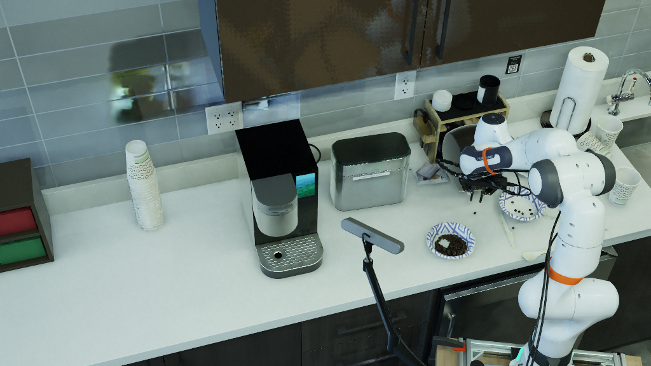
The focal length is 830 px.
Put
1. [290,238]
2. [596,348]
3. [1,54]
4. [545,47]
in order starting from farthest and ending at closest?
1. [596,348]
2. [545,47]
3. [290,238]
4. [1,54]

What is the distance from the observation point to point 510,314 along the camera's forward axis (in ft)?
9.067

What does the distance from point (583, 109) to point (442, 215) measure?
2.093 feet

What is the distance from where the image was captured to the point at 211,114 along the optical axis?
2.620m

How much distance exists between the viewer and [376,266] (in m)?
2.581

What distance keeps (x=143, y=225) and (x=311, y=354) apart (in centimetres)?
67.5

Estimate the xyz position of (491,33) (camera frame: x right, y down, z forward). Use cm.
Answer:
(45.5, -41.0, 228.4)

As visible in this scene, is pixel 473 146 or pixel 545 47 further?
pixel 545 47

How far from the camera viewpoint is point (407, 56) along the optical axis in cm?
222.6

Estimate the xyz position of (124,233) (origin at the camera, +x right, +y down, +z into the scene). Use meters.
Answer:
(-0.643, 0.162, 2.657)

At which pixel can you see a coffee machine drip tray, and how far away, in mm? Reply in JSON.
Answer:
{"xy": [288, 256], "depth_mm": 2552}

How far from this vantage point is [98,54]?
92.57 inches

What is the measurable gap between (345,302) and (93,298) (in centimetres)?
75.3

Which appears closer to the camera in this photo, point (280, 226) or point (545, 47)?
point (280, 226)

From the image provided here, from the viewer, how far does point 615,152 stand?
9.697 feet

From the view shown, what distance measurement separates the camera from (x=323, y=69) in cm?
219.6

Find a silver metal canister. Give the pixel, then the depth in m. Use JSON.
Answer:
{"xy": [382, 173], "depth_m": 2.639}

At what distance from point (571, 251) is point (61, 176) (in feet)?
5.134

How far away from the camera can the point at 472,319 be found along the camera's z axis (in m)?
2.711
